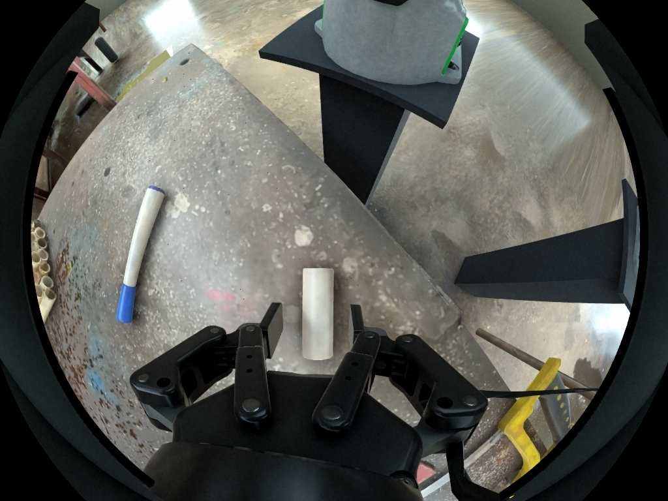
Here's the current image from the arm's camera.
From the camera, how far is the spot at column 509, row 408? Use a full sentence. The camera sees the spot at column 509, row 408 at a depth of 16.8 centimetres.
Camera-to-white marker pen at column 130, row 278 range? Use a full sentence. From where the picture was taken, the white marker pen at column 130, row 278 is about 16.8 centimetres away.
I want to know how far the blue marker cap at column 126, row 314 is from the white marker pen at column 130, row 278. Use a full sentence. The straight-line distance between the blue marker cap at column 126, row 314 and the white marker pen at column 130, row 278 is 3.5 centimetres.
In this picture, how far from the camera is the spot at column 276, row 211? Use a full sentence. The camera is separated from the spot at column 276, row 211 by 19.2 centimetres.
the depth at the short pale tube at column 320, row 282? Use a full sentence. The z-distance from the camera to the short pale tube at column 320, row 282 is 16.3 centimetres.
